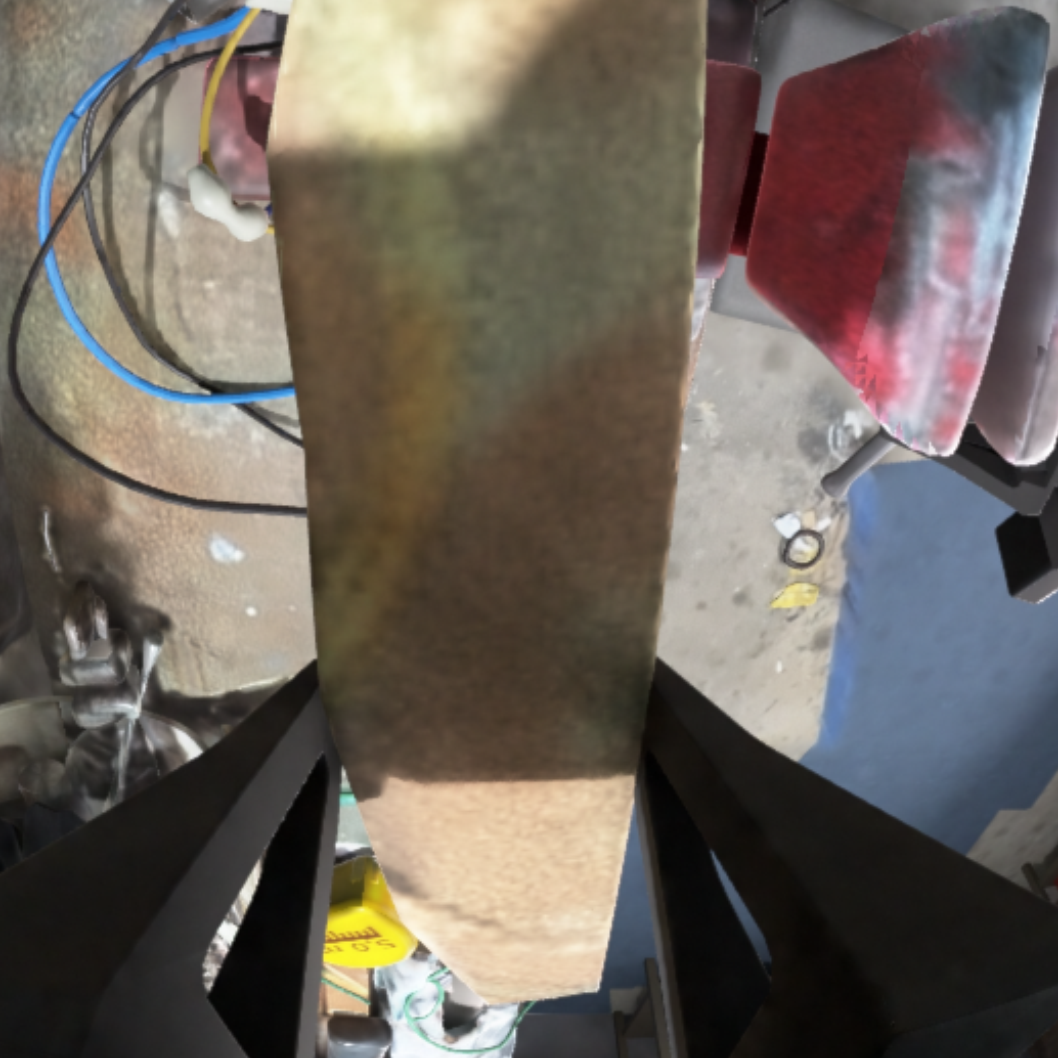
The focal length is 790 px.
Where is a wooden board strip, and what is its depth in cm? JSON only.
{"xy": [502, 760], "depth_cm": 10.6}
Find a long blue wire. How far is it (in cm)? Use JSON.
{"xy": [68, 310], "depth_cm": 21.7}
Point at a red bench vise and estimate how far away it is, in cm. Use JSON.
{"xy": [846, 197], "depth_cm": 15.0}
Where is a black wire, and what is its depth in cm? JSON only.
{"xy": [31, 414], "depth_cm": 16.9}
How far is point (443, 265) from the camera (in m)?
0.074
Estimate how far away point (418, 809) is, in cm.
11.1
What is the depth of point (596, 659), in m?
0.098
